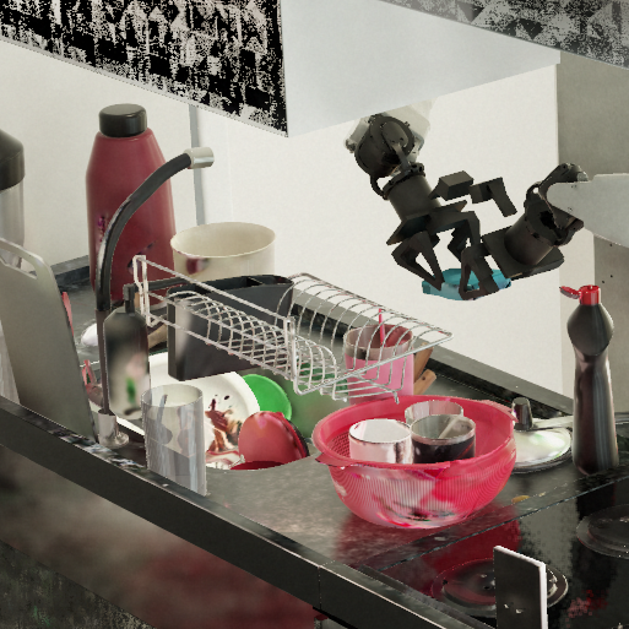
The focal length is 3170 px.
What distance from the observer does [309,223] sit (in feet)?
19.932

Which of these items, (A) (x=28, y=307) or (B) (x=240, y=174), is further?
(B) (x=240, y=174)

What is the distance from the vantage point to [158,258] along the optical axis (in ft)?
15.525

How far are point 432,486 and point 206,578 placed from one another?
18.63 inches

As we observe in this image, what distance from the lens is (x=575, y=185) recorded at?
3.936 metres

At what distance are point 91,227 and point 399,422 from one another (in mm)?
872

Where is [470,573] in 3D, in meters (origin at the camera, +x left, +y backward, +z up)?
(-0.186, -3.778, -0.308)

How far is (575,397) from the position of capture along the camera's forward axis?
408.7 centimetres

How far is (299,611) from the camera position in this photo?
413.3 centimetres

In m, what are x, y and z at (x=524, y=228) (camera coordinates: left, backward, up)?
(-0.265, -4.018, 0.109)

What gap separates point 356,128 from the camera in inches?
166.57

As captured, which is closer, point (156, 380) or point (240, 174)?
point (156, 380)

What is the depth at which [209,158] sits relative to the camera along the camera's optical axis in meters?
4.244

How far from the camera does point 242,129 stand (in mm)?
5919

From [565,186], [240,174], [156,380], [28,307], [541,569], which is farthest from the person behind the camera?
[240,174]

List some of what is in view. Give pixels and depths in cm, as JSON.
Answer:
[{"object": "grey cutting board", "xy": [30, 329], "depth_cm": 421.4}, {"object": "thin upright rectangular panel", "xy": [519, 579], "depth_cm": 343.7}, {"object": "black bottle", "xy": [601, 427], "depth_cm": 407.3}]

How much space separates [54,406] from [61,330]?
15.1cm

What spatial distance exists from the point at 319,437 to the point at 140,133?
0.870m
